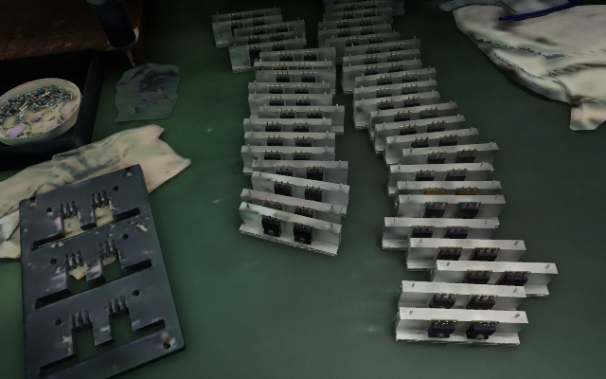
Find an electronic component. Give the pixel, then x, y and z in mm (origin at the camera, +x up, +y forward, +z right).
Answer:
(432, 325), at (-102, 320, 97)

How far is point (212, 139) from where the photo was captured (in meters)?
0.48

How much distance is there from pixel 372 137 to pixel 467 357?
234 millimetres

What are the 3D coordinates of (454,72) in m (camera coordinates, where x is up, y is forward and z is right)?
(0.146, 0.533, 0.190)

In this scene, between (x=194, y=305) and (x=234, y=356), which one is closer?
(x=234, y=356)

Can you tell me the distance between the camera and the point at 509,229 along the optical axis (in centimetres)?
39.5

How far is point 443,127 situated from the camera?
1.436ft

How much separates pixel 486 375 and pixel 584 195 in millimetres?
213

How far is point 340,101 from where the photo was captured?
508 mm

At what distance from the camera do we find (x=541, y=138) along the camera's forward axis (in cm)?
46.1

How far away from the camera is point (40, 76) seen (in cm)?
54.3

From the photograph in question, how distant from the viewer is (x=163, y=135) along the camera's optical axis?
0.48 meters

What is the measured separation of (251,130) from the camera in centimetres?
43.5

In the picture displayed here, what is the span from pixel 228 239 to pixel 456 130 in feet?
0.83

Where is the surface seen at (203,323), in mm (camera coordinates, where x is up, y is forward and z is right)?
(-110, 352, -82)

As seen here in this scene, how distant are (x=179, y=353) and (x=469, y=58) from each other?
0.48 meters

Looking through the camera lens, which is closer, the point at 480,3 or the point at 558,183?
the point at 558,183

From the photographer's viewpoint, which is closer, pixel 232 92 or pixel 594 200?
pixel 594 200

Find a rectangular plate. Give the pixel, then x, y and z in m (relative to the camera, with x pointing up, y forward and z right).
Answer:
(62, 315), at (-0.103, 0.348, -0.196)
